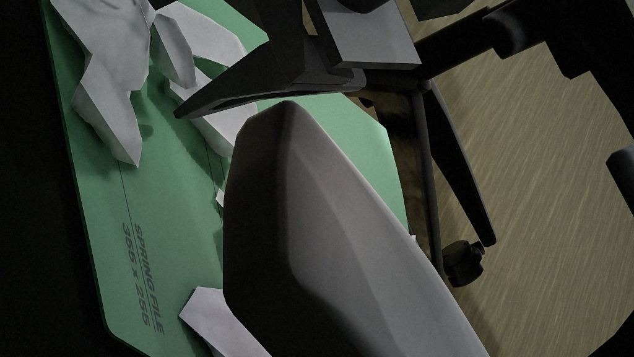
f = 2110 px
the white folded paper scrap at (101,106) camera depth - 84.3cm
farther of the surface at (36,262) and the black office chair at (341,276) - The surface at (36,262)
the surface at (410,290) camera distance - 64.2cm
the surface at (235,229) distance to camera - 59.2cm
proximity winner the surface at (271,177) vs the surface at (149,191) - The surface at (271,177)
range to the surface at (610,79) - 254.8cm
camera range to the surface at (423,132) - 278.9cm
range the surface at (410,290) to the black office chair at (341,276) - 5.1cm
